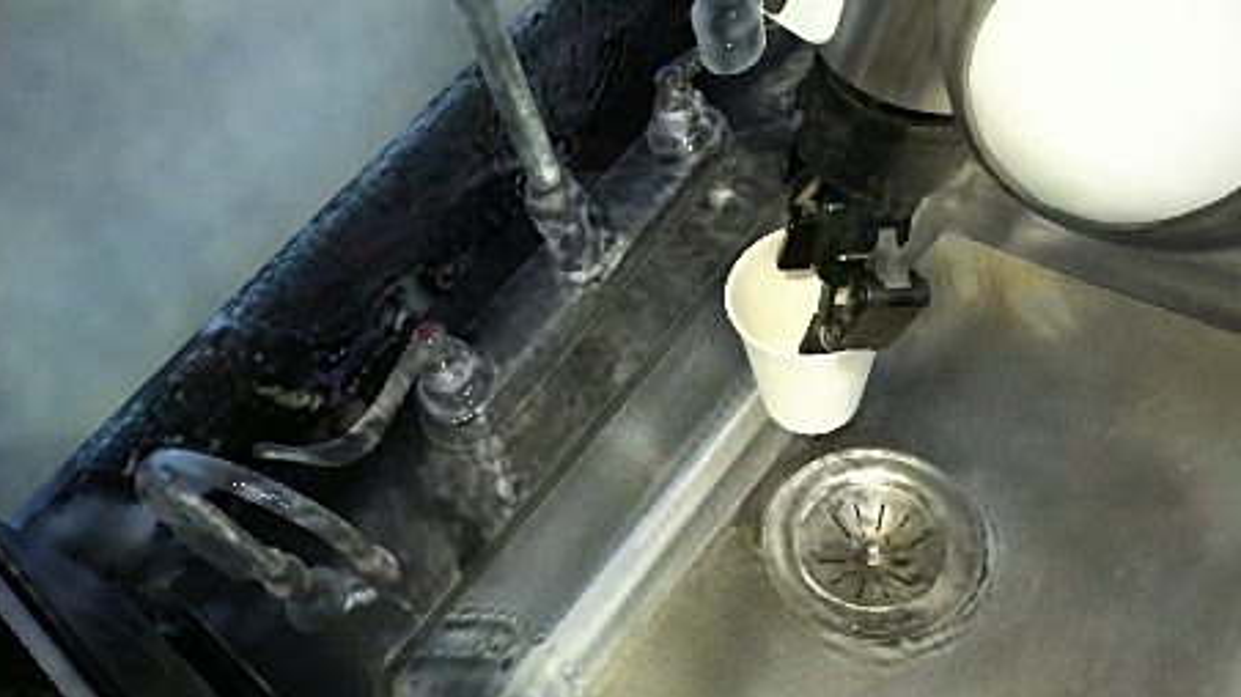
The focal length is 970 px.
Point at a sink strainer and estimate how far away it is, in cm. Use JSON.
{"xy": [866, 525], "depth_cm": 60.9}
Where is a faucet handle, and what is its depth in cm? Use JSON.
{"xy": [435, 336], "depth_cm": 47.6}
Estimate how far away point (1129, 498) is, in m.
0.548
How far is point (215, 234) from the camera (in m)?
0.470
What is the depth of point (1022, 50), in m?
0.211
